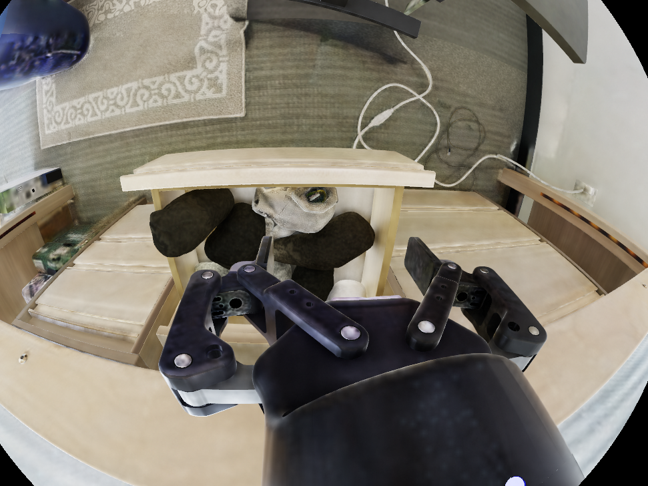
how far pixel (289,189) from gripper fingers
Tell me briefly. The separation between the fingertips and pixel (289,189) measures 7.6 inches.
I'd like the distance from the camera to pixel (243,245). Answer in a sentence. The estimated depth of pixel (243,245) from the camera is 14.3 inches.
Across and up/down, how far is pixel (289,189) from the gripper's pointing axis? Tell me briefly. Move the gripper 1.6 inches left and 0.4 inches down.
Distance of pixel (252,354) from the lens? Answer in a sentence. In this image, the depth of pixel (252,354) is roughly 13.7 inches.
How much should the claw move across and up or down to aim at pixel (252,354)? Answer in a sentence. Pointing the fingers straight at pixel (252,354) calls for a shift of 3.9 inches left and 9.2 inches down.
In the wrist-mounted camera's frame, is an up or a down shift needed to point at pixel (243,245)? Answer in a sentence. In the camera picture, the jaws need to travel toward pixel (243,245) by going down.
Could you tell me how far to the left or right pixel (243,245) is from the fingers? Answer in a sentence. In the left-right direction, pixel (243,245) is displaced from the claw by 4.2 inches left.
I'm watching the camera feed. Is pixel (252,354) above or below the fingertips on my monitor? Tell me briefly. Pixel (252,354) appears below the fingertips in the image.
